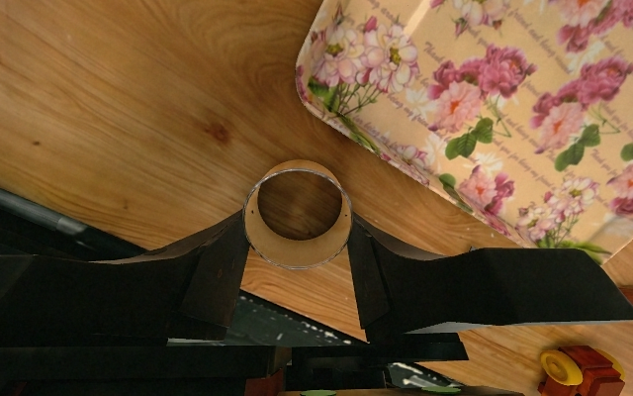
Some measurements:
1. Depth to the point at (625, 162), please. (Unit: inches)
~6.2 in
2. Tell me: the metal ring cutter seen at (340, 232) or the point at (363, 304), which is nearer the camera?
The point at (363, 304)
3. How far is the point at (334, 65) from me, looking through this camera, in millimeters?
~127 mm
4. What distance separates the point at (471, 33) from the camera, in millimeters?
~125 mm
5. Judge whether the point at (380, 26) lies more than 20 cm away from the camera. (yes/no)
No
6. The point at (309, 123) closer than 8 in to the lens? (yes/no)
Yes
